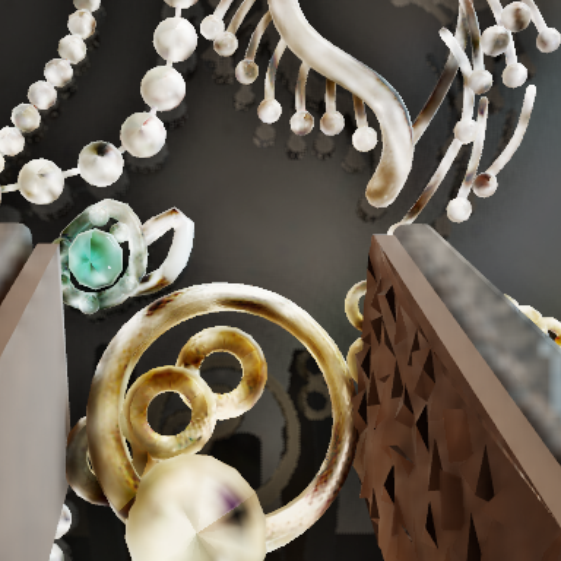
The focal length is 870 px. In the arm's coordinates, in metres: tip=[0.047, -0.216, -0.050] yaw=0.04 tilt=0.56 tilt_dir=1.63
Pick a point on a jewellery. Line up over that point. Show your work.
Jewellery: pixel (396, 146)
Spot straight below the gripper: (212, 386)
Gap right in the picture ~ 0.025 m
Gap up in the picture ~ 0.032 m
Picture right, in the arm's axes = (cos(yaw), sin(yaw)) = (cos(0.04), sin(0.04)) = (0.999, 0.040)
Picture up, in the arm's axes = (-sin(yaw), cos(yaw)) = (-0.040, 0.999)
Move = gap right * picture right + gap up * picture up = 0.025 * (0.999, 0.040) + 0.032 * (-0.040, 0.999) = (0.024, 0.033) m
Target = tip + move = (0.047, -0.216) + (0.024, 0.033) = (0.071, -0.183) m
Distance to move = sqrt(0.024**2 + 0.033**2) = 0.041 m
Lined up to begin with (within 0.02 m)? 0.041 >= 0.02, so no
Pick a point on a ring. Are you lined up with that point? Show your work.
Ring: pixel (105, 256)
Spot straight below the gripper: (212, 386)
Gap right in the picture ~ -0.013 m
Gap up in the picture ~ 0.017 m
Picture right, in the arm's axes = (cos(yaw), sin(yaw)) = (cos(0.04), sin(0.04)) = (0.999, 0.040)
Picture up, in the arm's axes = (-sin(yaw), cos(yaw)) = (-0.040, 0.999)
Move = gap right * picture right + gap up * picture up = -0.013 * (0.999, 0.040) + 0.017 * (-0.040, 0.999) = (-0.014, 0.016) m
Target = tip + move = (0.047, -0.216) + (-0.014, 0.016) = (0.033, -0.200) m
Distance to move = sqrt((-0.014)**2 + 0.016**2) = 0.021 m
Lined up (within 0.02 m)? 0.021 >= 0.02, so no
